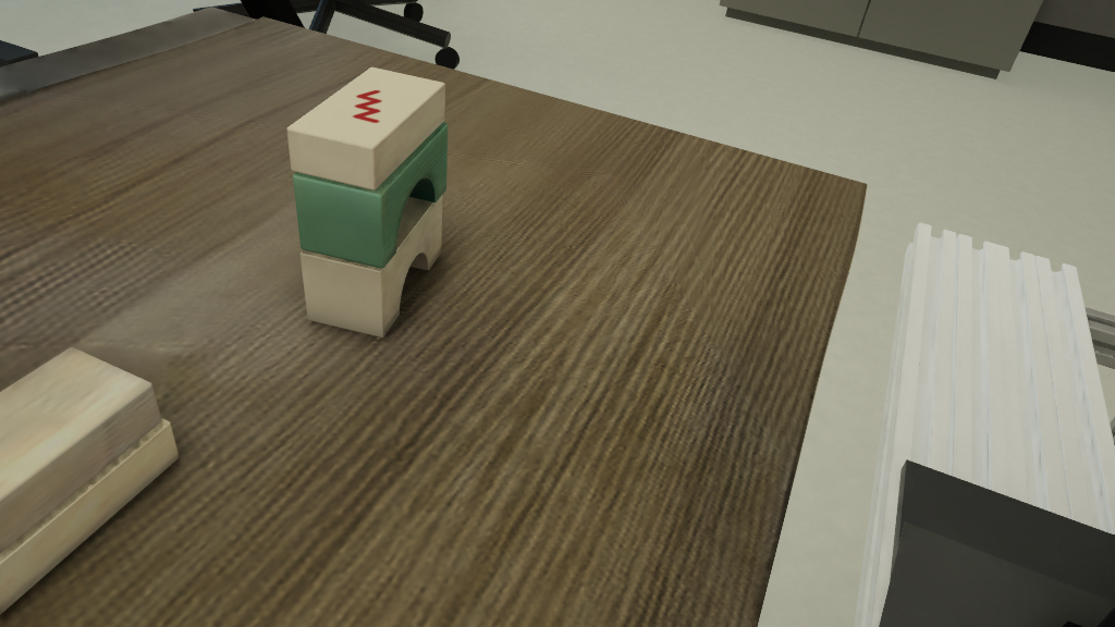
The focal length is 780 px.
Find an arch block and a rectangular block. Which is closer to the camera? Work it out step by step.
Arch block: pixel (357, 308), depth ≈ 27.4 cm
Rectangular block: pixel (90, 428), depth ≈ 19.5 cm
Depths: 19.5 < 27.4
Closer: rectangular block
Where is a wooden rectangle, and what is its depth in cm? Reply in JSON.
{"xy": [137, 470], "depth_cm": 21.2}
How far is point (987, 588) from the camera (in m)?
0.229
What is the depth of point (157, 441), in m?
0.216
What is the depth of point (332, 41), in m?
0.512
